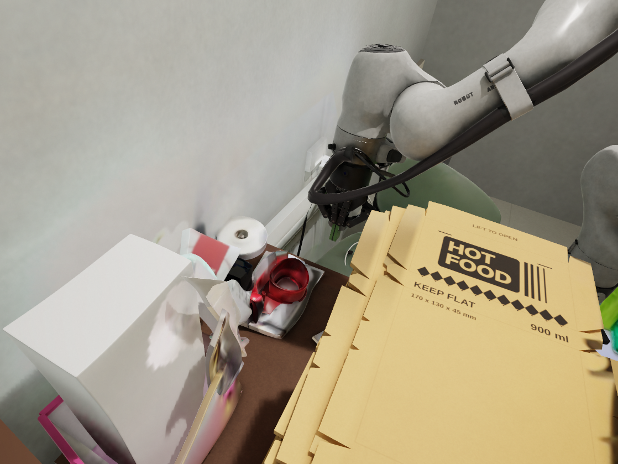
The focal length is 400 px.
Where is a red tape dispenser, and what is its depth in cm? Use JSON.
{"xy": [278, 262], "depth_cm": 85.1}
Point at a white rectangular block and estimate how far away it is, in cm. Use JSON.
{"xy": [115, 309], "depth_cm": 42.9}
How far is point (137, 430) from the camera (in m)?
0.504
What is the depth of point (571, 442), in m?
0.304
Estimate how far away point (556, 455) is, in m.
0.294
